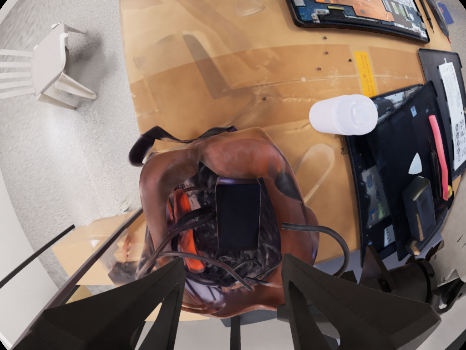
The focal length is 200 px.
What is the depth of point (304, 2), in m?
0.176
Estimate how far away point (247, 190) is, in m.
0.148
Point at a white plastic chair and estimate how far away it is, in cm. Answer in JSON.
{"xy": [54, 52], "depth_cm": 73.8}
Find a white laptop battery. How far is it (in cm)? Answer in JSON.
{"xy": [455, 160], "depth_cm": 22.6}
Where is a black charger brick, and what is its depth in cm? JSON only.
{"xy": [244, 218], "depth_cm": 15.3}
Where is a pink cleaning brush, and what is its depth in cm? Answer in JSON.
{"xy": [447, 190], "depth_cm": 21.8}
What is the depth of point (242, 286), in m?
0.245
